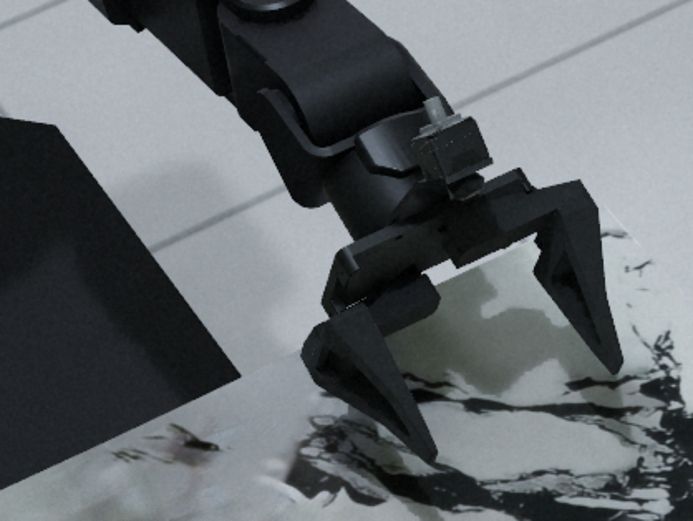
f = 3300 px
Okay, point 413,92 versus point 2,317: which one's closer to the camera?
Point 413,92
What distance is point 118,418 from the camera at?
2.25 m
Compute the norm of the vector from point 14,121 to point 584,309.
0.95 m
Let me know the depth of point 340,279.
1.54 m
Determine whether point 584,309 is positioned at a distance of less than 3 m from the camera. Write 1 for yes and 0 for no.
1
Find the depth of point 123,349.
2.29 m
